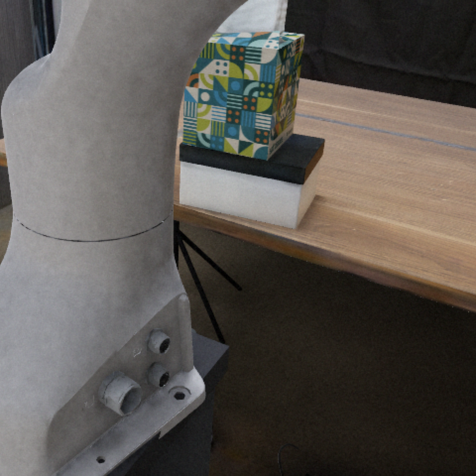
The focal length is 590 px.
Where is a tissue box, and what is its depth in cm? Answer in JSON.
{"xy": [245, 90], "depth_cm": 67.2}
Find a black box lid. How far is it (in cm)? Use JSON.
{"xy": [293, 156], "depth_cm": 71.5}
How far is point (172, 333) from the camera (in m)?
0.42
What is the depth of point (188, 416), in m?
0.45
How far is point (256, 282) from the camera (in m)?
2.19
